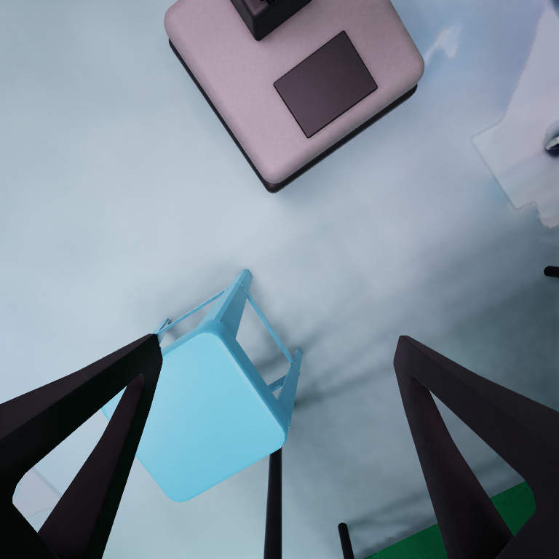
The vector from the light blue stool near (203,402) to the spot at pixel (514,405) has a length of 22.2 inches.
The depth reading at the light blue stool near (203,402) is 21.9 inches.
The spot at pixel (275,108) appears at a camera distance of 28.3 inches.
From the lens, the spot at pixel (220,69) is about 27.9 inches away.
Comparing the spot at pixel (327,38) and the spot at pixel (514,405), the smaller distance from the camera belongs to the spot at pixel (514,405).
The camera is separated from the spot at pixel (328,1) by 27.0 inches.
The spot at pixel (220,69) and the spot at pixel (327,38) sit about 10.1 inches from each other.
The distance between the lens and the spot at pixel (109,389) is 3.2 inches.
